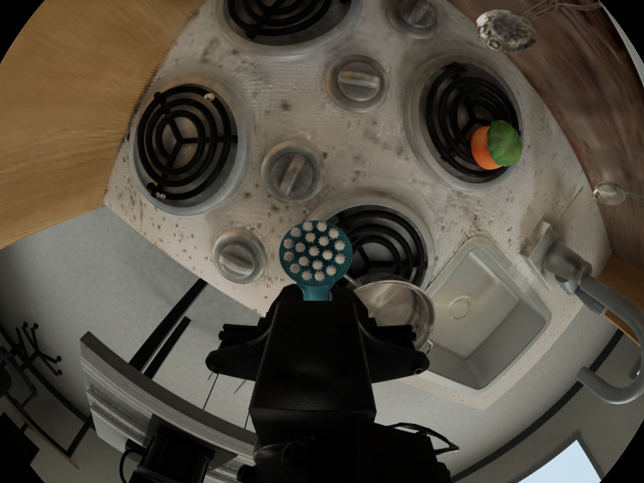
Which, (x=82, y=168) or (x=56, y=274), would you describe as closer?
(x=82, y=168)

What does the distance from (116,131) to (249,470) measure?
0.284 metres

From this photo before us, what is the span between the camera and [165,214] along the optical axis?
220 millimetres

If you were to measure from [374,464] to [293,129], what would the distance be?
0.216 metres

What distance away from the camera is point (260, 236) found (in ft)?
0.748

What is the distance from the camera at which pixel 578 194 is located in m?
0.208

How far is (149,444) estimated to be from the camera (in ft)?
0.706

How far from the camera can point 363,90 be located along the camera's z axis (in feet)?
0.579

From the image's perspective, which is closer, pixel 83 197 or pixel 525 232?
pixel 83 197

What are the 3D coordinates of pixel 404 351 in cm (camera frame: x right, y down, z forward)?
(3.5, 4.7, 9.7)

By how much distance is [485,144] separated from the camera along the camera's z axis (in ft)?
0.522

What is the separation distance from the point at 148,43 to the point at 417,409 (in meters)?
1.748

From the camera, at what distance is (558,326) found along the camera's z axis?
0.279m

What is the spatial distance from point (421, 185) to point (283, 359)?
0.198m

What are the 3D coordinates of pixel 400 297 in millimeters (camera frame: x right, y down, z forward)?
(74, 52, 227)

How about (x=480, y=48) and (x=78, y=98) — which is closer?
(x=78, y=98)

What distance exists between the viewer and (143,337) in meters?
1.043
